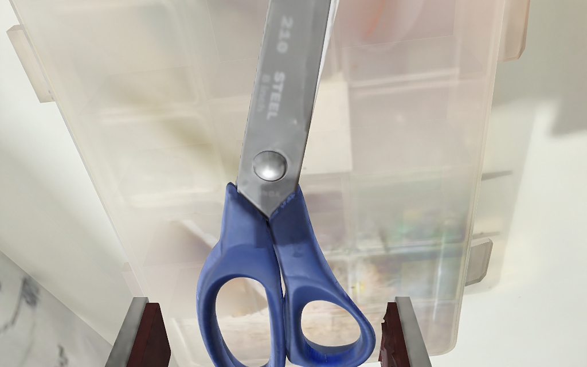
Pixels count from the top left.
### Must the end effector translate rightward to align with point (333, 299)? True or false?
True

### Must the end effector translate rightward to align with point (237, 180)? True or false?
False

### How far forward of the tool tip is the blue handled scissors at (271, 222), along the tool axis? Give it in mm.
33 millimetres more.

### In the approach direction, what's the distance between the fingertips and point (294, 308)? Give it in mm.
Roughly 33 millimetres ahead of the tips.

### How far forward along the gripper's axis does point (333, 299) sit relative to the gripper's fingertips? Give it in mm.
Roughly 31 millimetres ahead of the tips.

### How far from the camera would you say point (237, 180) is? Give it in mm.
Depth: 144 millimetres.

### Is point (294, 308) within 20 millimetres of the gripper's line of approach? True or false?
False

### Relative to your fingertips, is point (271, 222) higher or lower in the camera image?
Point (271, 222) is higher in the camera image.

